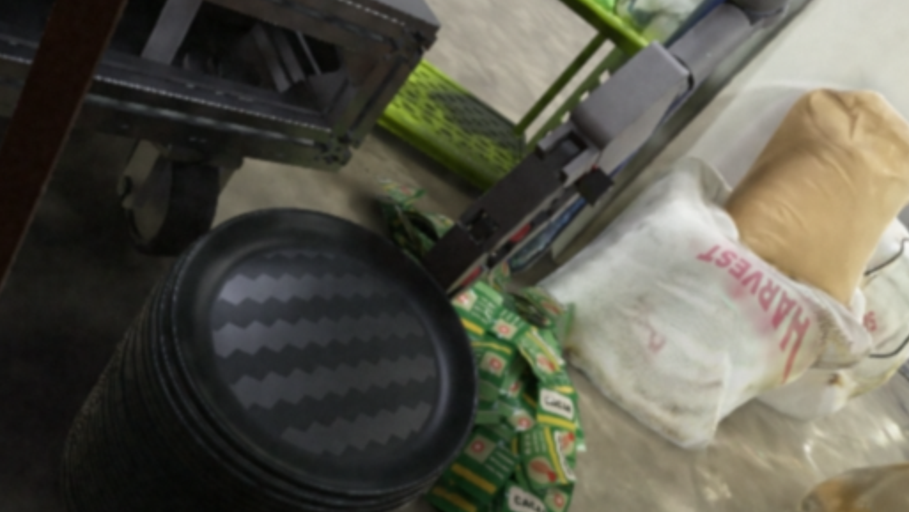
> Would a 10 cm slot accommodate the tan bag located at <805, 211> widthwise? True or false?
False.
